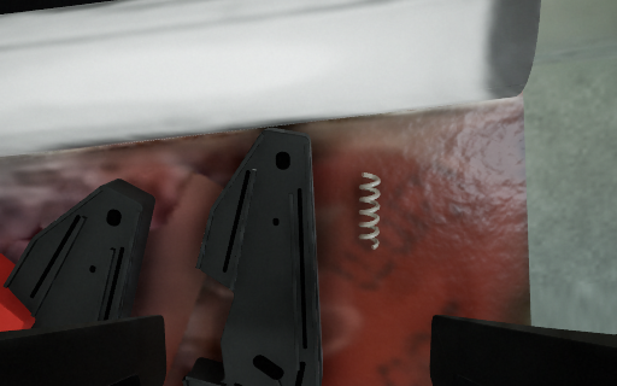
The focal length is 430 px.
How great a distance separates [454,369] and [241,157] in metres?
0.086

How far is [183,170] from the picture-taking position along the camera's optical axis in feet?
0.451

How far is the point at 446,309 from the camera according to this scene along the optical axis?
14.4cm

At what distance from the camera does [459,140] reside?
0.432 ft

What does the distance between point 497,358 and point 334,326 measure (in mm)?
88

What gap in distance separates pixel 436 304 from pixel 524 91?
78.6 cm

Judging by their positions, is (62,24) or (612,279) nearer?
(62,24)

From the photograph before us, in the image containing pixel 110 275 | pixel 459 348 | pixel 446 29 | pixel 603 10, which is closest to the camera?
pixel 459 348

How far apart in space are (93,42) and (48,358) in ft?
0.297

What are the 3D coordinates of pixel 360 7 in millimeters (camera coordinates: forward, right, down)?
(112, 14, -48)

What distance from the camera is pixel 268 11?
0.114 m

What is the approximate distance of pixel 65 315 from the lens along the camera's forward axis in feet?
0.447

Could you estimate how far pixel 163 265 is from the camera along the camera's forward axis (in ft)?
0.476

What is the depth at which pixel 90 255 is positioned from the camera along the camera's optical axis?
0.431 feet

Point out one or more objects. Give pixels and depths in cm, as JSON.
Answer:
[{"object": "spring", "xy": [369, 198], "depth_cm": 13.0}]

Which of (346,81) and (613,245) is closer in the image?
(346,81)

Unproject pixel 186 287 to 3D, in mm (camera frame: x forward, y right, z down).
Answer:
(146, -41, 32)

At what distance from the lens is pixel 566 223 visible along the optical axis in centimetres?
85.8
